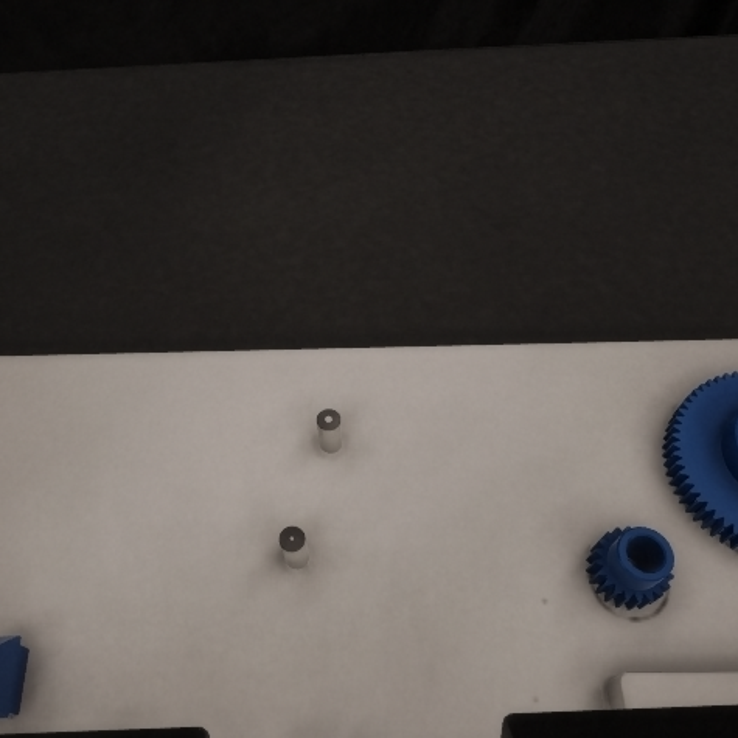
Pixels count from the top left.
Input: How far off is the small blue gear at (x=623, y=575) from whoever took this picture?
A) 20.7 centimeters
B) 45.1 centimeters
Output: A) 20.7 centimeters
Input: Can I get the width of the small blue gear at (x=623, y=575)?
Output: 2.4 centimeters
